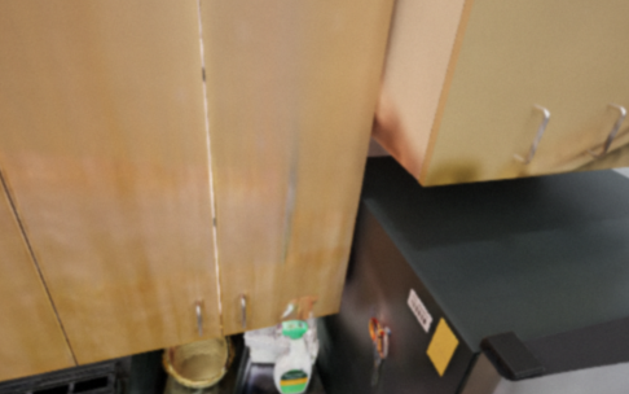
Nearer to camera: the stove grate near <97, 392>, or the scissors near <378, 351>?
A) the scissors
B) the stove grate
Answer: A
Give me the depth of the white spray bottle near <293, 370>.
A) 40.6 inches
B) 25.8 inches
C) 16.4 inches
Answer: A
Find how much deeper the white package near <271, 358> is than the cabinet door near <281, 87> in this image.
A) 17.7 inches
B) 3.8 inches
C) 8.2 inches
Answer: A
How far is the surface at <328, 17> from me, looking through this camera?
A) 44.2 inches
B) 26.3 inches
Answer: B
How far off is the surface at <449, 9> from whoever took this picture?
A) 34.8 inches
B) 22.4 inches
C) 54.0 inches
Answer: B
